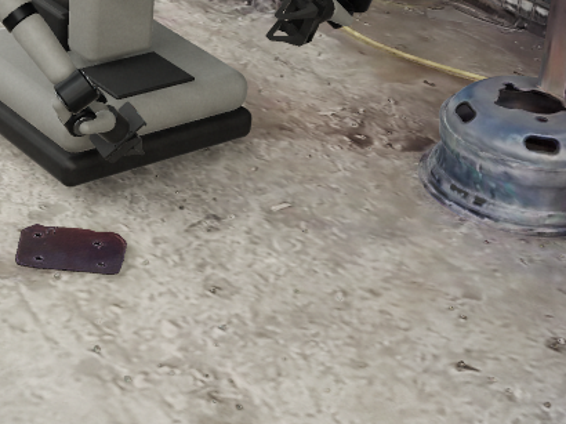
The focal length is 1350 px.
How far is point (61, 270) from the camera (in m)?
2.53
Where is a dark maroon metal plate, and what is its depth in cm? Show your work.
Position in the image: (111, 250)
Endpoints: (18, 244), (124, 254)
Size in pixels = sqrt((124 - 18)**2 + (254 - 244)**2) = 106 px
True size ~ 20.4 cm
Distance = focal length * true size / size in pixels = 1350 * 20.4 / 106 = 259.8 cm
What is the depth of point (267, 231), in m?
2.74
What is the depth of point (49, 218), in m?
2.69
